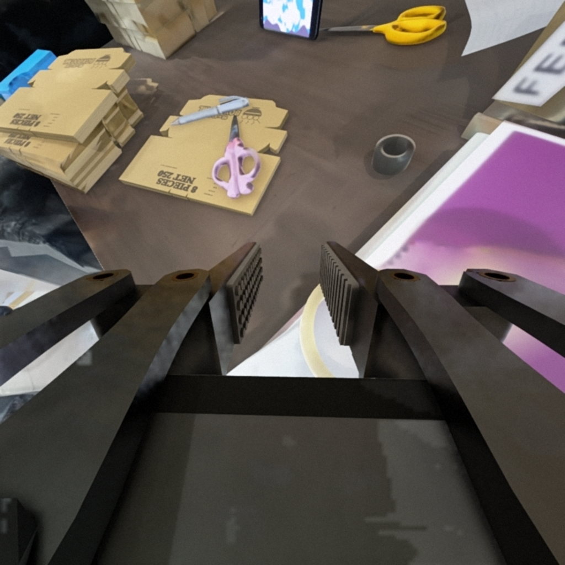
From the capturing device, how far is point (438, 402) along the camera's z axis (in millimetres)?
21

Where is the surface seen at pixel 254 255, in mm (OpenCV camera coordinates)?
(-13, -12, 90)

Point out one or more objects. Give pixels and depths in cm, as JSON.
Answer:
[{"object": "pink scissors", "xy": [235, 143], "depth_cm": 30.1}, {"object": "cream tape roll", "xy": [307, 315], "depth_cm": 13.3}, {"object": "month block", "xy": [546, 69], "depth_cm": 19.1}, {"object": "pale pen", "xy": [216, 108], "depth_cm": 34.3}]

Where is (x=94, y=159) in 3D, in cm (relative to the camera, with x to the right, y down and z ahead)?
(-33.3, -21.7, 34.8)

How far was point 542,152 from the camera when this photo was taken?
0.584ft

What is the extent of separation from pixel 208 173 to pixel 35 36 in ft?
2.356

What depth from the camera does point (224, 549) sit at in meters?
0.013

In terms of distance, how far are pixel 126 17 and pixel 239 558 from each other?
83.2cm

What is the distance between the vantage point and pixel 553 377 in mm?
126

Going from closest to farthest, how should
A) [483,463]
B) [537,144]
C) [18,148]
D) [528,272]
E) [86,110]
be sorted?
[483,463]
[528,272]
[537,144]
[86,110]
[18,148]

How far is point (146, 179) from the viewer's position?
12.81 inches

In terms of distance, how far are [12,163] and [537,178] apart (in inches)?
51.10

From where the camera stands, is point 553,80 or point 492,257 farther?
point 553,80

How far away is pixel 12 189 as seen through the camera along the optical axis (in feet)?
2.229

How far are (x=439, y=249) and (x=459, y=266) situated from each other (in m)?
0.020

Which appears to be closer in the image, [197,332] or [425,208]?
[197,332]

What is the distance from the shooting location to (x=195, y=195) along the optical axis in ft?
0.973

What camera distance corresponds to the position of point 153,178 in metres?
0.323
